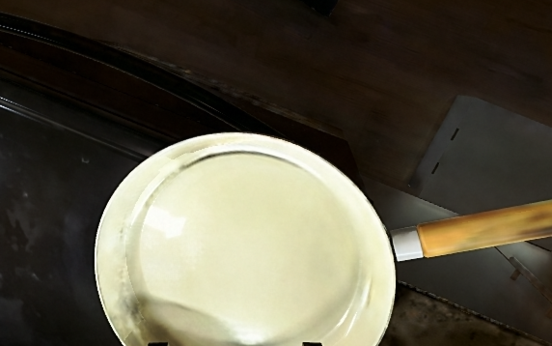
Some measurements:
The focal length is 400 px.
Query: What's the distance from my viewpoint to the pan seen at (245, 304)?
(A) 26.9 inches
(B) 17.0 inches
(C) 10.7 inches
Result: (B)
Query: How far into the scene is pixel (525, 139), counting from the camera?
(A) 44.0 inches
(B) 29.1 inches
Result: (A)
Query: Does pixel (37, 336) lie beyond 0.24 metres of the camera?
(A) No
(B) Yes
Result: (B)
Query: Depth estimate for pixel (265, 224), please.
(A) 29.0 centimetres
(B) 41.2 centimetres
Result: (B)
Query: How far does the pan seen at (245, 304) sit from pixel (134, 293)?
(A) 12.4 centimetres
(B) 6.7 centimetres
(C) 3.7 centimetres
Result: (A)
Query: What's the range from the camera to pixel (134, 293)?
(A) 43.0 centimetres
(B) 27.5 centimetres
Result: (A)
